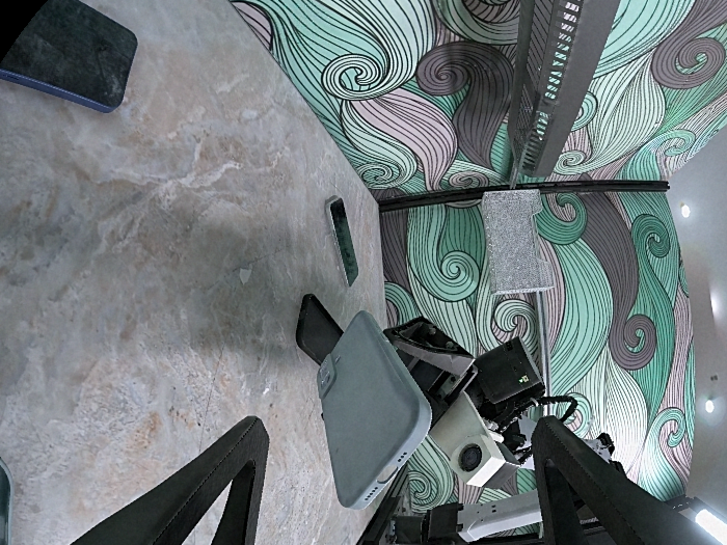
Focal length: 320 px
1. What's the distance between the gripper's fingertips and the spot at 248,315? I need it in meters. Just the number.
0.229
2. The gripper tips — how far from the spot at 532,92? I need it in meters. Just the number.
0.430
3. How far forward along the gripper's pointing direction does the spot at 90,291 sit relative to the gripper's fingertips? I need it in meters. Just the number.
0.047
